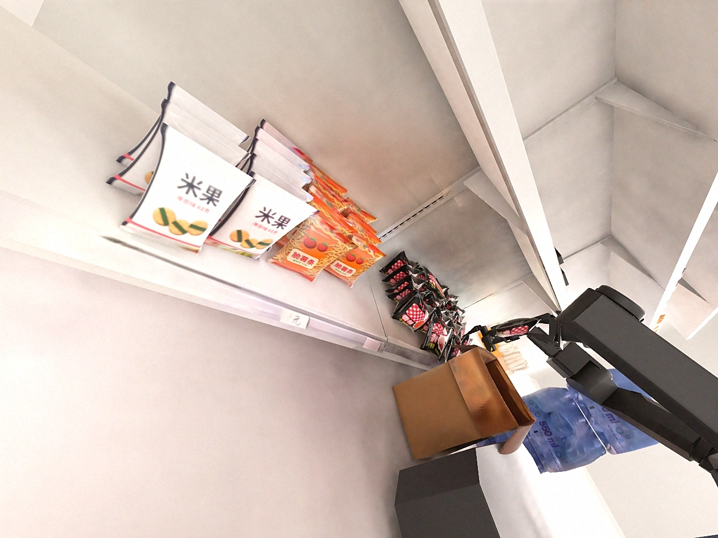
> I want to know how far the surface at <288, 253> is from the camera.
25.0 inches
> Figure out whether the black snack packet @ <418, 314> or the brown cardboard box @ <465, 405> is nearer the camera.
the brown cardboard box
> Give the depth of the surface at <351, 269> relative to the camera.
31.8 inches
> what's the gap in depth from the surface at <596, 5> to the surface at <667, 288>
23.5 inches
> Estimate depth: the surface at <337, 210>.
30.7 inches
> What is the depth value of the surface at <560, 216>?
47.8 inches
